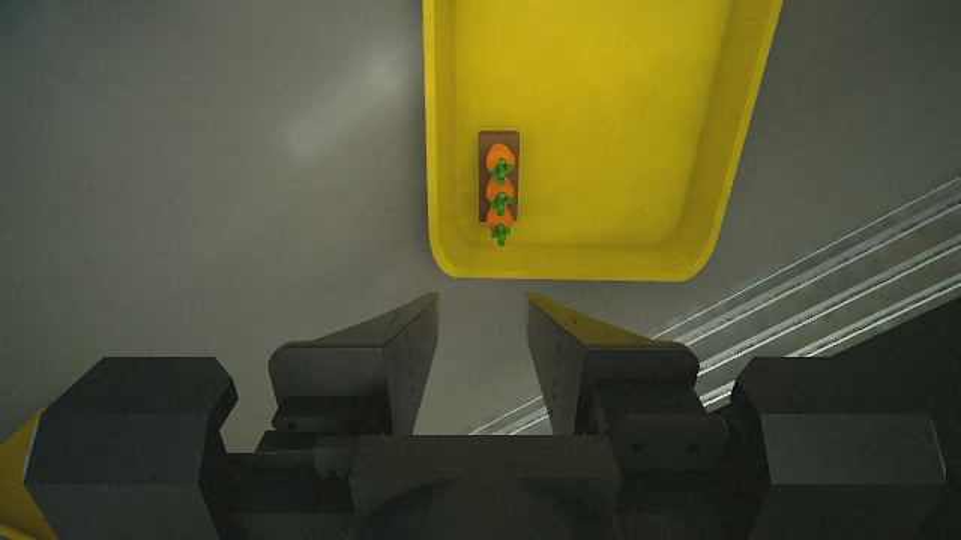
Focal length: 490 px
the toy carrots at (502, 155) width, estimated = 2.1 centimetres
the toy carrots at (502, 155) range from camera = 23.5 centimetres
